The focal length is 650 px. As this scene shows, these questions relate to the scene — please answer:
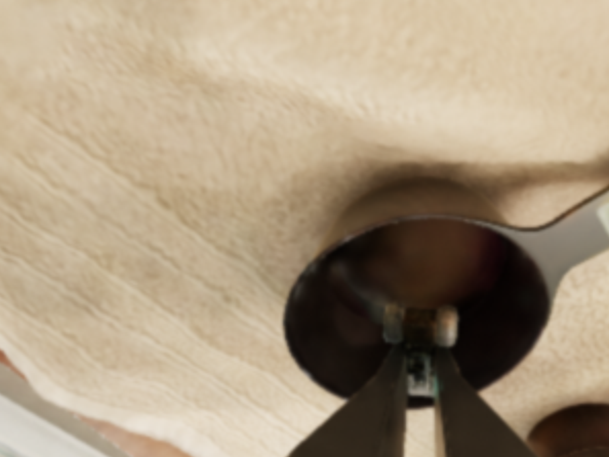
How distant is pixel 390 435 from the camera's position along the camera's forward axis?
0.166 m

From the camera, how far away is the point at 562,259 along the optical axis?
0.193 m

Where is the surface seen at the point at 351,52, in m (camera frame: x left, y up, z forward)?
(-0.014, 0.050, 0.182)

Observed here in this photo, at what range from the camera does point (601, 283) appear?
241 mm

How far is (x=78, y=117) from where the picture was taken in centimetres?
23.5

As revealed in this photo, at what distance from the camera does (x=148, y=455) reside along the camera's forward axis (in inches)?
13.65

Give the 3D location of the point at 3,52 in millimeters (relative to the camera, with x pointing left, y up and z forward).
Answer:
(91, 56, 224)

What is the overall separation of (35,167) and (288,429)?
0.514 feet

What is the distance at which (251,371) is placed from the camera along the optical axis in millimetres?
294

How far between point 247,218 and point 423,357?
0.279 ft

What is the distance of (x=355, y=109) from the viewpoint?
0.626ft

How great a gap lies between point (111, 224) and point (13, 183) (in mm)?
35

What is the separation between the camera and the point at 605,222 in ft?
0.606

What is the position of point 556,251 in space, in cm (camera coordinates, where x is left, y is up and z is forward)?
(-7.8, -0.7, 19.2)

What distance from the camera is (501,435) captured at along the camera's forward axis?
14.7 cm

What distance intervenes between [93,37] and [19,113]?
0.047m

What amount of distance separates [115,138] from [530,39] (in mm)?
142
